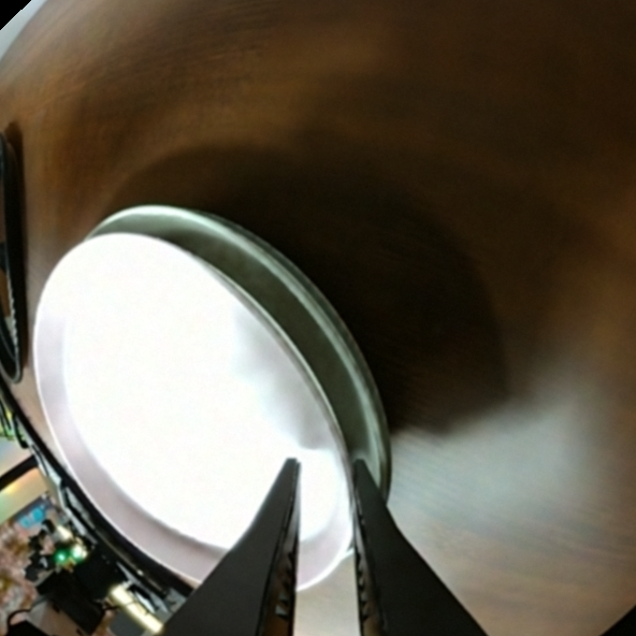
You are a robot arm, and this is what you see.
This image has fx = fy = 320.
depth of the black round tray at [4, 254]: 26.6 centimeters
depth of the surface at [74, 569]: 22.2 centimeters
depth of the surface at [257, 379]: 10.8 centimeters
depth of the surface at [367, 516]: 6.7 centimeters
